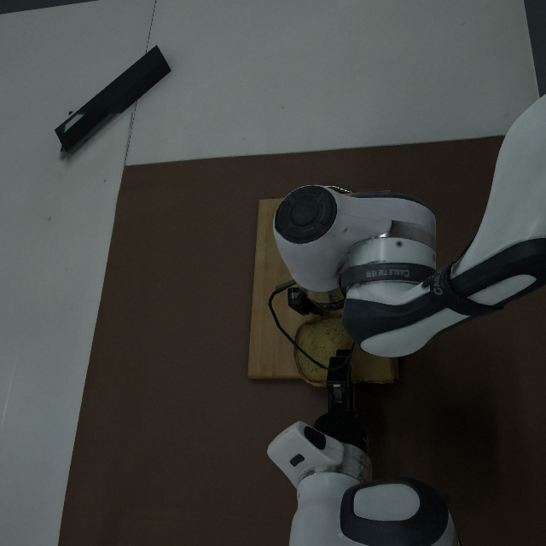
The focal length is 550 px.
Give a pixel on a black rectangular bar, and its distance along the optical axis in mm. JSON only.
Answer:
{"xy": [96, 111], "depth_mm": 1167}

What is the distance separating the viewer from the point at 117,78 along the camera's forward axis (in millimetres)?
1191

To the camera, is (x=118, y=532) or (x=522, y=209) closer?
(x=522, y=209)

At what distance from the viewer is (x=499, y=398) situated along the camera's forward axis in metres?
0.819

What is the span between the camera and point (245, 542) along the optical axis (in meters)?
0.816

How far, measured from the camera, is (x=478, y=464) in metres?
0.792

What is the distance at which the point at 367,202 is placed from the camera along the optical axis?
0.595 m

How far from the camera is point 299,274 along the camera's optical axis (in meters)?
0.644

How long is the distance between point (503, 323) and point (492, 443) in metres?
0.182

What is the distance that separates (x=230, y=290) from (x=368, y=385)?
0.290m

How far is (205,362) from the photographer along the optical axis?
0.939m

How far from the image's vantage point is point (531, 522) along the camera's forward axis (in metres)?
0.751

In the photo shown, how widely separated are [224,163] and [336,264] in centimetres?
53.4

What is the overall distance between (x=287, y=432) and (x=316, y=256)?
0.223 metres

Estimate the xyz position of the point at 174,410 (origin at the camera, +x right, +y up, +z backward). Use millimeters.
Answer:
(-163, -228, -918)

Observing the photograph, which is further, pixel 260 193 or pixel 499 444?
pixel 260 193

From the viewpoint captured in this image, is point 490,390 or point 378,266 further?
point 490,390

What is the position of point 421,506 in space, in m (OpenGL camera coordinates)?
(0.149, -0.235, -0.558)
